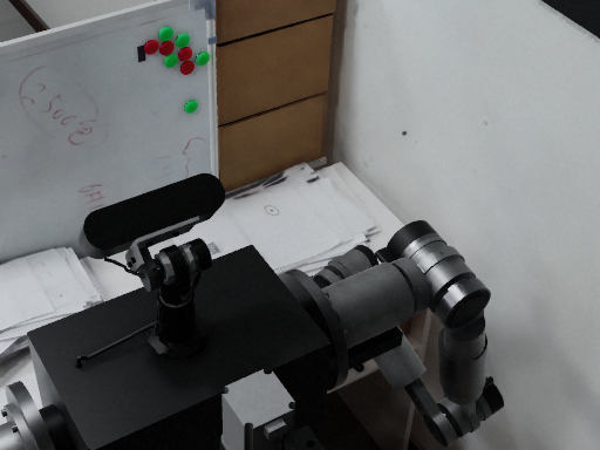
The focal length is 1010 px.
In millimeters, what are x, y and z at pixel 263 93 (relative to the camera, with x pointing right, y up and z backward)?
(-74, 264, -2021)

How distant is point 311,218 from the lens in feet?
6.764

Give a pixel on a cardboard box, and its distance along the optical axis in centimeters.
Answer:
(302,70), 204.3 centimeters

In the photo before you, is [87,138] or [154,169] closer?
[87,138]

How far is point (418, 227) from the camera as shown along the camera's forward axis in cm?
133.1

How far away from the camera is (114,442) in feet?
3.333

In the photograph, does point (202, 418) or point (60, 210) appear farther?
point (60, 210)

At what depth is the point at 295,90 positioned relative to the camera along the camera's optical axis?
2.067 m

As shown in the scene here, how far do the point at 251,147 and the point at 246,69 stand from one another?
0.638 ft

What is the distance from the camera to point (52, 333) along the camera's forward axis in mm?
1113

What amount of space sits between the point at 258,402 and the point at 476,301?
0.437 meters

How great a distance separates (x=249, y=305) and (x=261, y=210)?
92.9cm

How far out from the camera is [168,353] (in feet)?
3.583

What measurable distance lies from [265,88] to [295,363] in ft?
3.302

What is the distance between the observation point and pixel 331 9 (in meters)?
1.981

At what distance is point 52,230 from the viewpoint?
6.229 ft

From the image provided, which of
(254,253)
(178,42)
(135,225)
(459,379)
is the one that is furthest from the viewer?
(178,42)

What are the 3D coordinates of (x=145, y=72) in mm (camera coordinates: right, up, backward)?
(-274, 272, -1791)
